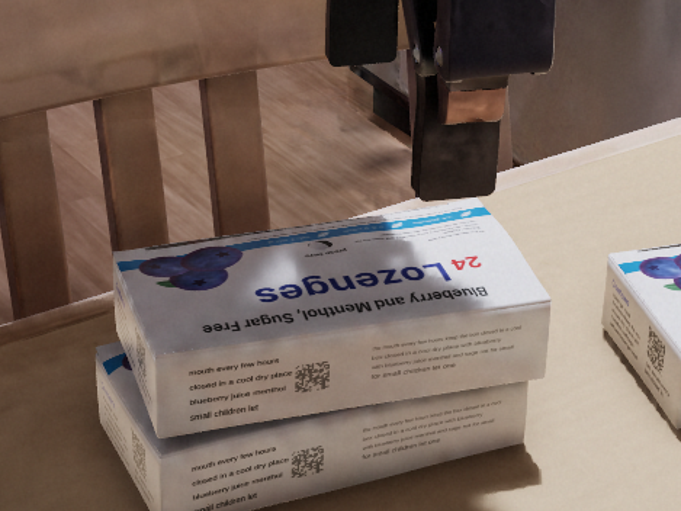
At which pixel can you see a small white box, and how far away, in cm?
[249,333], 54.9 cm

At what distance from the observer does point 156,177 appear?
0.79 metres

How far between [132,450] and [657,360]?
0.17m

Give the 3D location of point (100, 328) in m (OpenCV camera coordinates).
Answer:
(-0.083, 0.025, 0.663)

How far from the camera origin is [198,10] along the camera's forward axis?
2.538 feet

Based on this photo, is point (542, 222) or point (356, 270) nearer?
point (356, 270)

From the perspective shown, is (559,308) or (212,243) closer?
(212,243)

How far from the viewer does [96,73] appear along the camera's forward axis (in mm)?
764

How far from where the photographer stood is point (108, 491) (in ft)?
1.91

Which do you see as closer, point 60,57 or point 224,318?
point 224,318

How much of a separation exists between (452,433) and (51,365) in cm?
14.1

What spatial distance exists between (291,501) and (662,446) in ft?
0.40

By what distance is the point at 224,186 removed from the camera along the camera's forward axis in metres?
0.81

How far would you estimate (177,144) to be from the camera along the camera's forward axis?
8.274 ft

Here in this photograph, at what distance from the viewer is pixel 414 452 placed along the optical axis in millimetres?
591

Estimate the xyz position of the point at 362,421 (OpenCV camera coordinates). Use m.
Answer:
(0.007, 0.050, 0.576)

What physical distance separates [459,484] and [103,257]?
1.71 meters

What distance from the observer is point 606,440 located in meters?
0.61
